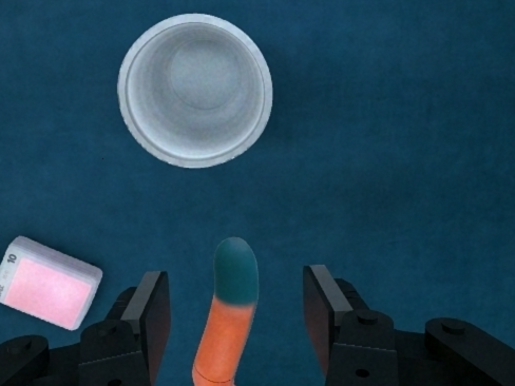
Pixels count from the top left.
For the jaws to reach the white container located at (x=214, y=71), they need to travel 0.01 m left, 0.09 m up and 0.18 m forward.
The axial distance from the jaws to the orange bent stick located at (x=221, y=341) is 0.03 m.
In the tool frame, the surface at (x=91, y=103) is offset from the fingertips by 0.10 m left, 0.07 m up and 0.19 m forward.
